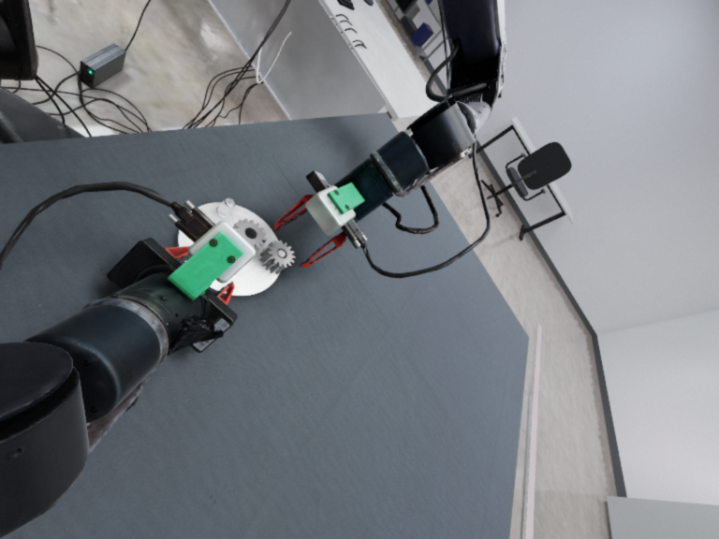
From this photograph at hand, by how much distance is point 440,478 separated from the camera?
0.502m

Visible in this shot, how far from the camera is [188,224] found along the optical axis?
0.253 meters

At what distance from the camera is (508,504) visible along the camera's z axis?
1.965ft

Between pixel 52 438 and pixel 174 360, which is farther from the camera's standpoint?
pixel 174 360

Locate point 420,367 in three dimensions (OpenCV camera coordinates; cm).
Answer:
(11.8, 18.8, 58.0)

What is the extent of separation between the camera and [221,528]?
287 millimetres

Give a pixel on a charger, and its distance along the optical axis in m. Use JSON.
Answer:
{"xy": [101, 68], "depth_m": 1.230}

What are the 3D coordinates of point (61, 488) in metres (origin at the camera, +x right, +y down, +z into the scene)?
(-0.140, 0.103, 0.142)

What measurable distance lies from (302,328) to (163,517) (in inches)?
9.18

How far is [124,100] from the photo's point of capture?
4.377 ft

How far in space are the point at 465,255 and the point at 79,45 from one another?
182.1 centimetres

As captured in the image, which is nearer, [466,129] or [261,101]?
[466,129]

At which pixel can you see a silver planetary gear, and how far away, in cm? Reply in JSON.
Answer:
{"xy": [279, 266], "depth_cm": 40.8}

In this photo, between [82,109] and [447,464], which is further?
[82,109]

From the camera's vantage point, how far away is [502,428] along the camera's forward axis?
692mm

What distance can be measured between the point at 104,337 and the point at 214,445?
0.197 metres

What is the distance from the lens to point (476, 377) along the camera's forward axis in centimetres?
70.3

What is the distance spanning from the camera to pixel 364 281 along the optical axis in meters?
0.567

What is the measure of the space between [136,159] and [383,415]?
1.603 feet
